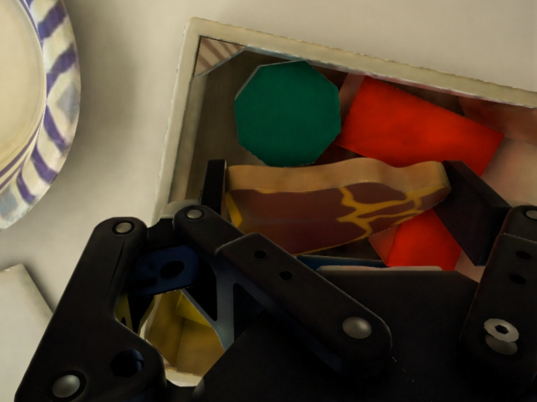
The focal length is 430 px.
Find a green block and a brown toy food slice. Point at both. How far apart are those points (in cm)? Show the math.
Green block: pixel (287, 112), depth ~ 15.4 cm
Brown toy food slice: pixel (341, 213), depth ~ 16.4 cm
Offset across the image ~ 4.3 cm
Depth offset = 16.4 - 15.4 = 1.0 cm
Straight-line distance = sqrt(offset across the image**2 + depth offset**2) = sqrt(4.3**2 + 1.0**2) = 4.4 cm
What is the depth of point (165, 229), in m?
0.121
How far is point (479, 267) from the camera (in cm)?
16.7
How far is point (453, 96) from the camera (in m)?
0.191
